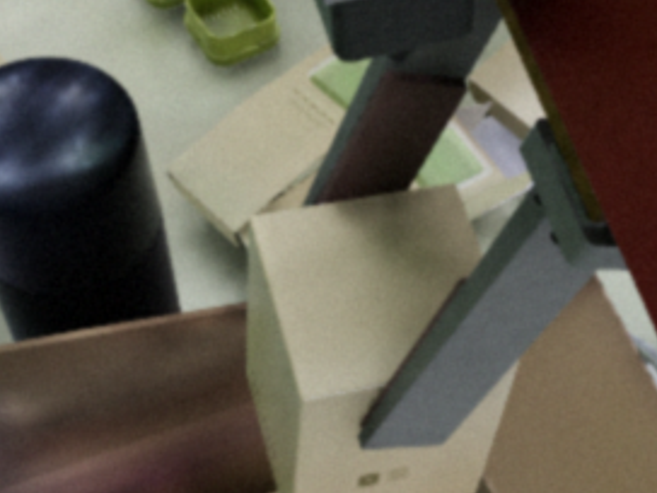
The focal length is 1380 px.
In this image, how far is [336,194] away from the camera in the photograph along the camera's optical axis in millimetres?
313

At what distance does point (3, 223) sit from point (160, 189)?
0.906 ft

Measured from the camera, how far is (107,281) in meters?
0.441

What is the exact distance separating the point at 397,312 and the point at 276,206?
1.098 feet

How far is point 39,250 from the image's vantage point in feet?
1.372

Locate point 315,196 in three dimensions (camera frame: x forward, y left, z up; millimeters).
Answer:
(318, 3, 11)

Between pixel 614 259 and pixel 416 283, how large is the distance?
0.307ft

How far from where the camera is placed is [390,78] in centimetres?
28.8

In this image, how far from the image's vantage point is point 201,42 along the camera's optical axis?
72.7cm

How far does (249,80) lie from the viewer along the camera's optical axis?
72.3cm

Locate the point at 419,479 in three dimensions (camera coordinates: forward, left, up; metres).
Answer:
(0.331, -0.022, -0.056)

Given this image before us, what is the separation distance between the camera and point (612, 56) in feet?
0.653

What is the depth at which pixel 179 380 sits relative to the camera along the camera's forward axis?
0.440 metres

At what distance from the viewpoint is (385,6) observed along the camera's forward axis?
0.216 metres

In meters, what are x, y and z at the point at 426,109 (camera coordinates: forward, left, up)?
(0.297, -0.021, 0.029)
